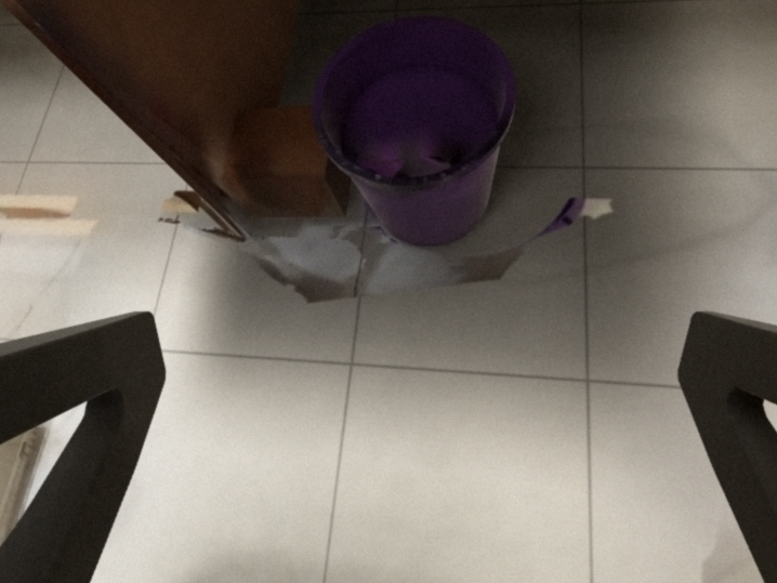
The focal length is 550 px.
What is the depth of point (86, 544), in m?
0.077
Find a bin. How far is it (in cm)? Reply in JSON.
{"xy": [422, 96], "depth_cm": 94.5}
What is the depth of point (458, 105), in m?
0.927
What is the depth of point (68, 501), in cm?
7.6
